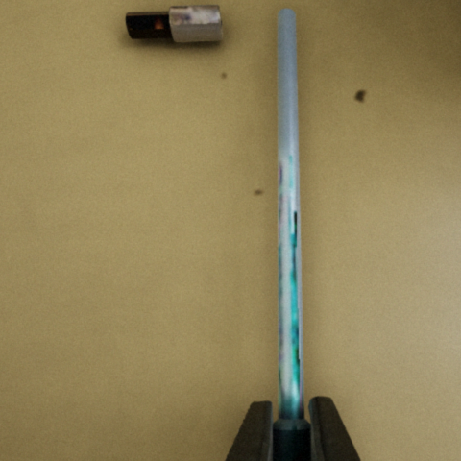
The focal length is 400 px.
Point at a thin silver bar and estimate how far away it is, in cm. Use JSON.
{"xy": [290, 419], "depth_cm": 9.4}
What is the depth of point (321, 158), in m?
0.148
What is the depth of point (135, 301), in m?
0.130
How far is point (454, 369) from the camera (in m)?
0.129
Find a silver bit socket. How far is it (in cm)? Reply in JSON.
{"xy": [198, 24], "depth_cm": 15.0}
